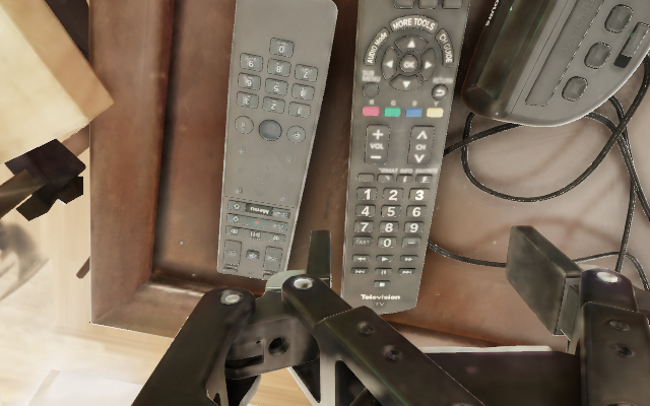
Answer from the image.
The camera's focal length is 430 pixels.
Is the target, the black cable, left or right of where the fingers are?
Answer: right
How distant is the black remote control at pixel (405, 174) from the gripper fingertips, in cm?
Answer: about 7.5 cm
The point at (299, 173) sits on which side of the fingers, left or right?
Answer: left
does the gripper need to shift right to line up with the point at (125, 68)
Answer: no
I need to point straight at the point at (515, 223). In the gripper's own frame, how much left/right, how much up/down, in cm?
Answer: right by 8.8 cm and down by 3.5 cm
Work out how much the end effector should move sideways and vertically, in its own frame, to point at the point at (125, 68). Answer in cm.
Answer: left by 13.2 cm and up by 6.2 cm
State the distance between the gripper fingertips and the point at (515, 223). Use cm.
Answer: about 14.3 cm
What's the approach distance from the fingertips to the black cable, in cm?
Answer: about 8.0 cm
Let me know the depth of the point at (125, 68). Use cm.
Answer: about 21.0 cm
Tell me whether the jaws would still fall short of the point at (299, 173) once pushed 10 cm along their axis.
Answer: no
